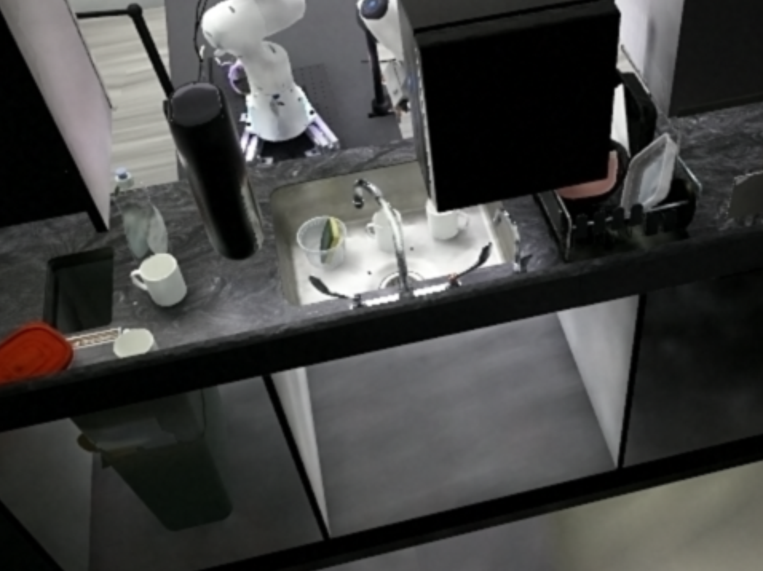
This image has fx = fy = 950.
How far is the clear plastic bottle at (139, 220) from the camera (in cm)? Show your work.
Real size ≈ 8.3 cm
Edge pixels: (124, 226), (161, 214)
Size in pixels = √((161 - 124)² + (226 - 214)²) = 39 px
Depth = focal length · real size / size in pixels = 950 · 8.3 / 39 = 202.2 cm
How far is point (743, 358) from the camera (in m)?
2.80
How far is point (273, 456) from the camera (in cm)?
264.7
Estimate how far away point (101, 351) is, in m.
1.96
